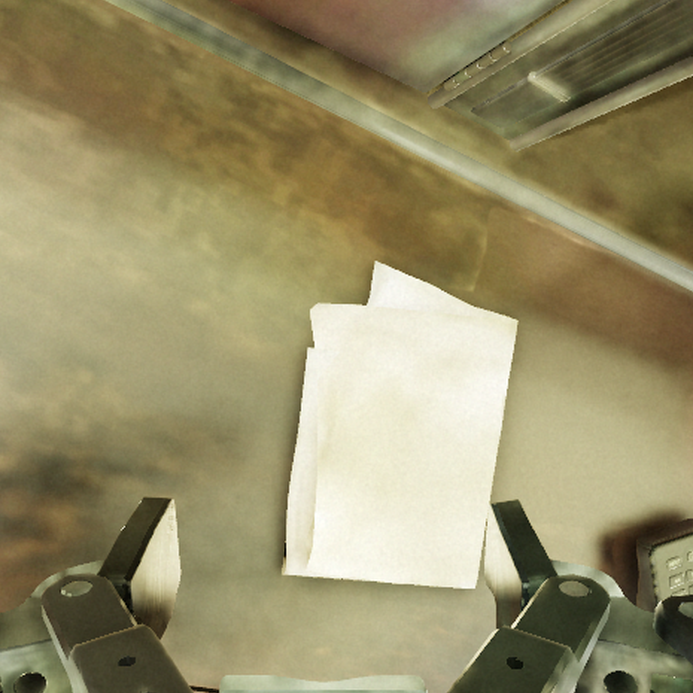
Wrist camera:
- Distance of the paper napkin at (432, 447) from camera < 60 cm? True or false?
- True
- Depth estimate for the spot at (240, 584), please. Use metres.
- 0.276 m
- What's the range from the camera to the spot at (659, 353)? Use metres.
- 0.360 m
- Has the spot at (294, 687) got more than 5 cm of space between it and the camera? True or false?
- True
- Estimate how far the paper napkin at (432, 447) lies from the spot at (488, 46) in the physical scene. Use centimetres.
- 14.5 cm
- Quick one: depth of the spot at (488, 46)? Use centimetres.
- 26.1 cm
